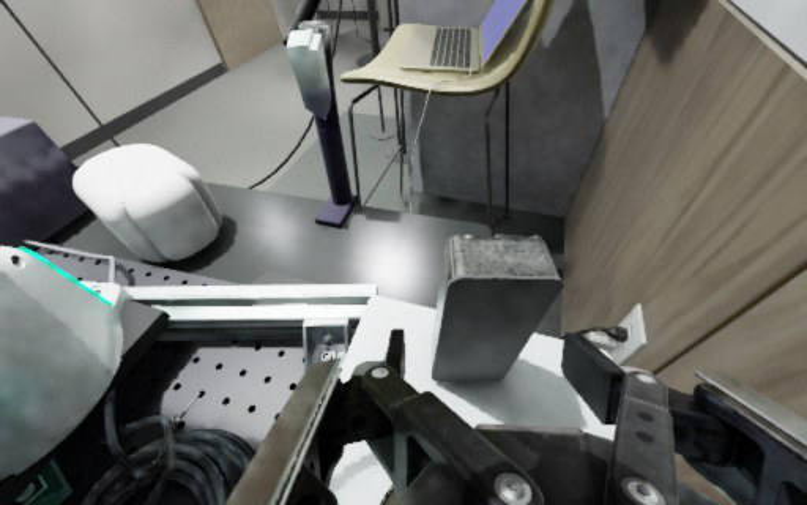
In this wrist-cam shot, is the white rounded container near (119,194) on the left or the right side of the fingers?
left
Left or right: where is the grey cable coil near (152,458) relative to the jaws?
left
Up-down offset from the TCP line to the grey cable coil near (152,458), per the wrist camera? Give it in cm. Leave out the unit. Use signs: + is down.
12.3
How far apart are the jaw tips and pixel (37,447)? Give it in cm. Leave out the unit.
29.1
